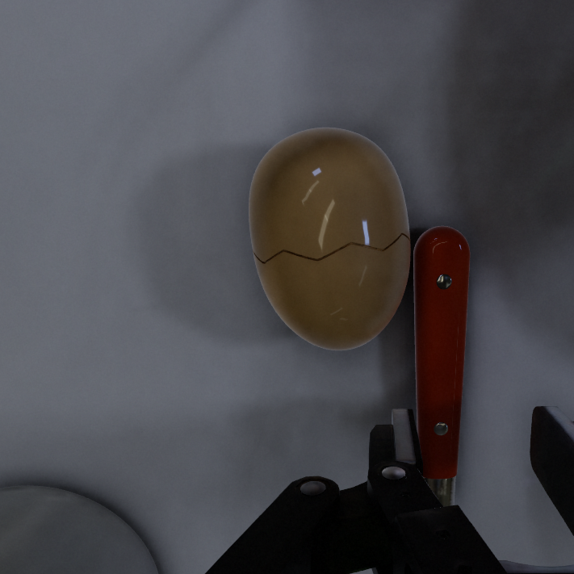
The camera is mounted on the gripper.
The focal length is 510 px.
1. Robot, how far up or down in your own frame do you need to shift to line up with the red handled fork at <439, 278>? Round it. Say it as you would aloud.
Five centimetres up.
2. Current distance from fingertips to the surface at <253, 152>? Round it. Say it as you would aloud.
Eleven centimetres.
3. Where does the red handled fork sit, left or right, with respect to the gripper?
Left.
